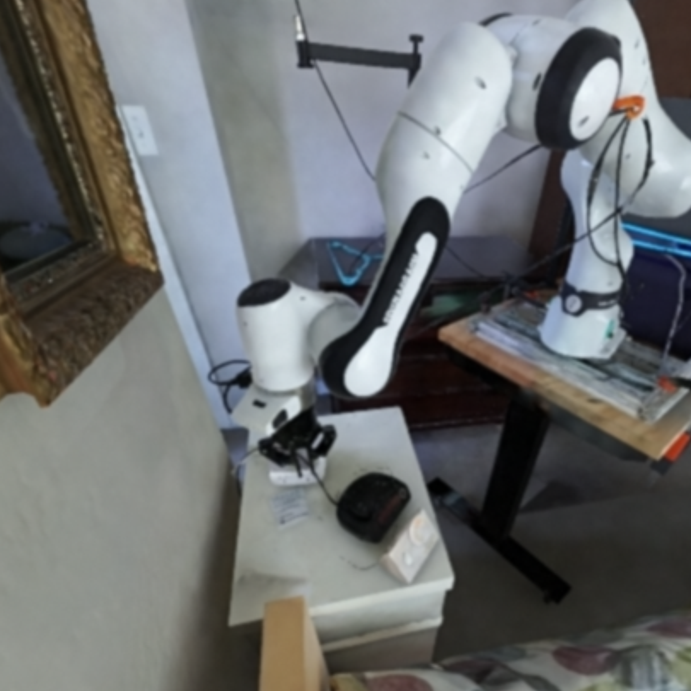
nearer to lens (the spot at pixel (164, 128) / the black alarm clock at (365, 509)): The black alarm clock at (365, 509).
distance from the black alarm clock at (365, 509) to the spot at pixel (444, 82): 57.7 centimetres.
nearer item, the spot at pixel (171, 40) vs the spot at pixel (514, 667): The spot at pixel (514, 667).
the spot at pixel (579, 41) range from camera: 44.7 centimetres.
